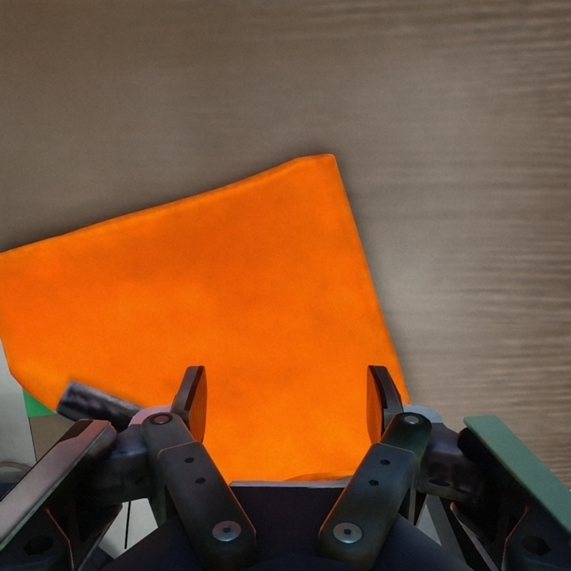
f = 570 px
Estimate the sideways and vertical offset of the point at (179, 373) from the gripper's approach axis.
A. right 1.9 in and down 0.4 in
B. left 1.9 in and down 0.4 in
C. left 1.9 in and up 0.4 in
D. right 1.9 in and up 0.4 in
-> B
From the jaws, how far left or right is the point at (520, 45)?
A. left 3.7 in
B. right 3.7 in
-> B
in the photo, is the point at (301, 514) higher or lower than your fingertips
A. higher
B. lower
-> B
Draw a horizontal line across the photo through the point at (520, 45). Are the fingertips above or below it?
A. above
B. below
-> B
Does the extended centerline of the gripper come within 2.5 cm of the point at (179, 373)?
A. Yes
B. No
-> B
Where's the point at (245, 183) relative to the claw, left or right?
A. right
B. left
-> B
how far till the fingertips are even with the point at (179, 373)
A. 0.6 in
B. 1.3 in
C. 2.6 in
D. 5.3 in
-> B
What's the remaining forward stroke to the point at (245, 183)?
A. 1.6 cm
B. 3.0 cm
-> B
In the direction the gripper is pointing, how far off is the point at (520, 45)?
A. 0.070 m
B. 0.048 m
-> B
